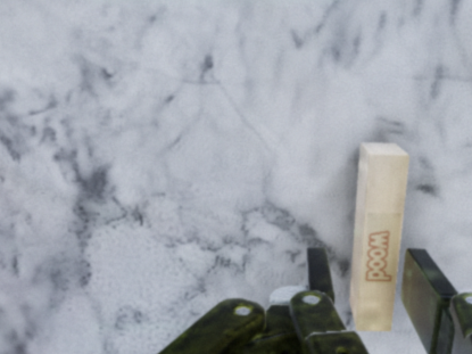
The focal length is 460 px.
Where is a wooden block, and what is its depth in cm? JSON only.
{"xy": [375, 301], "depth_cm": 18.6}
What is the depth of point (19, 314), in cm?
22.0
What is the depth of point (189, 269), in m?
0.211
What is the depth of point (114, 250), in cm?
20.9
